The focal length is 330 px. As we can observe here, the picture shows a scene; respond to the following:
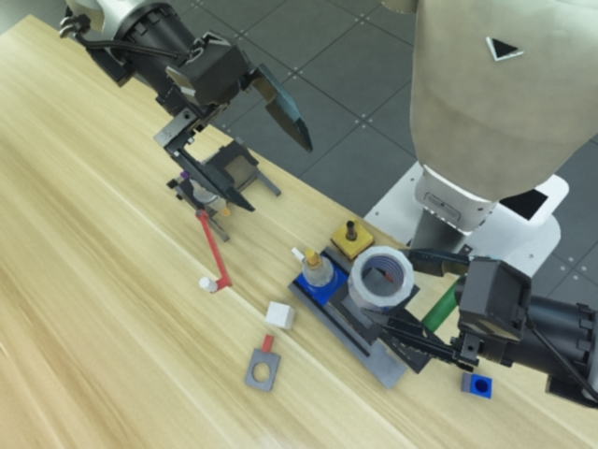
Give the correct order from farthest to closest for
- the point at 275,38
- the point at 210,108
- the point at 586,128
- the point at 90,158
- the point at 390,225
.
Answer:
the point at 275,38
the point at 390,225
the point at 90,158
the point at 586,128
the point at 210,108

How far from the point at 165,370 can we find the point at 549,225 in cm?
113.8

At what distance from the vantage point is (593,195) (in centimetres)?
124.8

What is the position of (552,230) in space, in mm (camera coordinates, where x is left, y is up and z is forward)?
(-784, -19, 1034)

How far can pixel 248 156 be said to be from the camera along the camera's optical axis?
0.56 meters

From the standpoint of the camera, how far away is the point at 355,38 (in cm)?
180.2

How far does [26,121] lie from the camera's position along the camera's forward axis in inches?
33.89

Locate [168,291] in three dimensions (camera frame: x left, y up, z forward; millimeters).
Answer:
(232, -119, 596)

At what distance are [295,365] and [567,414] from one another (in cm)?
35.7

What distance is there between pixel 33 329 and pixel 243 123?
4.317 feet

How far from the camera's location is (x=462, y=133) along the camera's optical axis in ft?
1.26

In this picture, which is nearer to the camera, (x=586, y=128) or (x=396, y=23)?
(x=586, y=128)

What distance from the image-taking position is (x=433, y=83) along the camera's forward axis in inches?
14.24

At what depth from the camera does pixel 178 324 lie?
568 mm

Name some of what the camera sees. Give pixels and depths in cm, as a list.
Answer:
- dark grey rack (230, 157): 56.3 cm
- white block (274, 315): 49.9 cm
- blue block (473, 383): 41.7 cm
- holder (316, 276): 46.5 cm
- sleeve (405, 283): 25.0 cm

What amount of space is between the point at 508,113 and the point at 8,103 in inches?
45.93

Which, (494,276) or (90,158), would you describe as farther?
(90,158)

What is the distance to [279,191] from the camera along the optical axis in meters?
0.62
